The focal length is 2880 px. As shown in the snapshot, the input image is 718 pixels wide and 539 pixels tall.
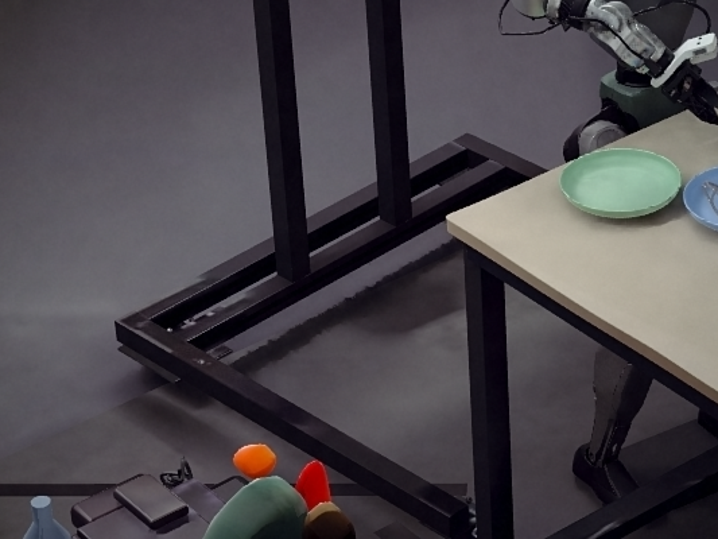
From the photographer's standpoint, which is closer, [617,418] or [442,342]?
[617,418]

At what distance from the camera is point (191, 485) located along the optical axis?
12.357 feet

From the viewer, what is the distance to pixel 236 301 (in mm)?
5509

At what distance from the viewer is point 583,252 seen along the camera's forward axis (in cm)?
436.9

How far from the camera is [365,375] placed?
5.502 metres

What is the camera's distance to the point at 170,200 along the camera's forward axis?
20.006 feet

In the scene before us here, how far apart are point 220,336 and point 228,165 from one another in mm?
826

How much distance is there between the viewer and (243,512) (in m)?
3.382

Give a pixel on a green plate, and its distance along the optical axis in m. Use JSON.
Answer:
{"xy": [629, 175], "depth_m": 4.542}

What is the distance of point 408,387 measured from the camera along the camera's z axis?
546.0cm

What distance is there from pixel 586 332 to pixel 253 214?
72.38 inches

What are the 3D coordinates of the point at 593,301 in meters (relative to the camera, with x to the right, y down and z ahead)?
(0.347, 0.047, 4.256)

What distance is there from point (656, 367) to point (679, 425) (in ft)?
3.796

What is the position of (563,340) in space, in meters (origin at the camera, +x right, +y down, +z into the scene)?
(0.396, 0.137, 5.563)

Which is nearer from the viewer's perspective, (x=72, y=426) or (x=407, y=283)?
(x=72, y=426)

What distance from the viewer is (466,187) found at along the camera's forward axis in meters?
5.814

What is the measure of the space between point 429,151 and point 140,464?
1223 millimetres
